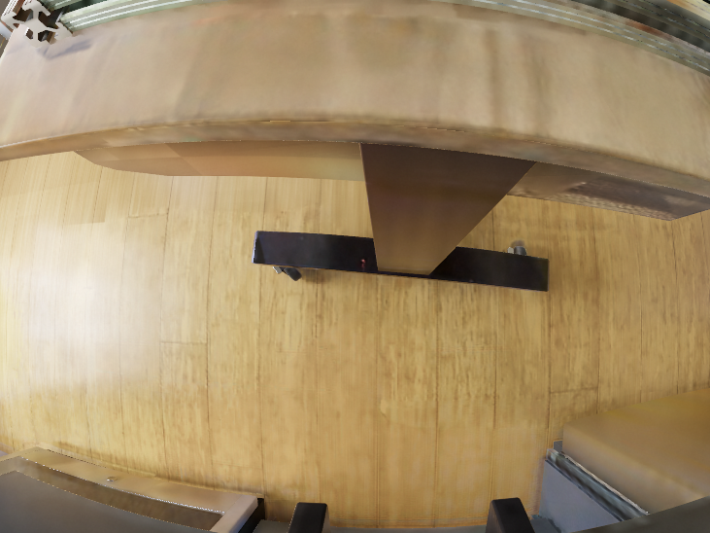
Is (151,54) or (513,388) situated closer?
(151,54)

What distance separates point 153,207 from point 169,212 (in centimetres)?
5.6

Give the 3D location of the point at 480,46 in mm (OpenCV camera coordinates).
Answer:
(52, -95, 148)

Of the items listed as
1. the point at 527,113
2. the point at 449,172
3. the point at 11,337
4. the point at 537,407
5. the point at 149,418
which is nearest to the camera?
the point at 527,113

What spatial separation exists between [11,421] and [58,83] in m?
1.415

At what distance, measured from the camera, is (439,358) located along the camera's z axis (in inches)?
34.37

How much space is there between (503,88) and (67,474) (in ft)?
3.825

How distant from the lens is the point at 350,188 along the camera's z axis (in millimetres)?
948

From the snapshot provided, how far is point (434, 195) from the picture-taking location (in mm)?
285

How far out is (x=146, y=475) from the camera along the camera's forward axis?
88.4 cm

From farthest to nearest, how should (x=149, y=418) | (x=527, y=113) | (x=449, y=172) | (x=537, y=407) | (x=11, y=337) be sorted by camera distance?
(x=11, y=337), (x=149, y=418), (x=537, y=407), (x=449, y=172), (x=527, y=113)

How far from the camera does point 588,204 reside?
29.9 cm

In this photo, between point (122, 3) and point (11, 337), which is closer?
point (122, 3)

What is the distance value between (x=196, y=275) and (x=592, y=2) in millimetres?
968

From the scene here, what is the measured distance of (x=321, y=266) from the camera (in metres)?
0.787

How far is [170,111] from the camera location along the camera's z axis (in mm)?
155

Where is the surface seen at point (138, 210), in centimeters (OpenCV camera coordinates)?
(-59.8, -15.6, 99.2)

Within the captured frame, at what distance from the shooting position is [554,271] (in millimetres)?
879

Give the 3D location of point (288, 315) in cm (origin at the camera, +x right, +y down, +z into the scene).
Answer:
(-15.3, 11.2, 91.5)

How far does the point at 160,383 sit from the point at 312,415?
405 millimetres

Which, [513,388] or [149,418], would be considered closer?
[513,388]

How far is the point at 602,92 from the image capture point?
0.141 m

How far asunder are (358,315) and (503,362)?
352mm
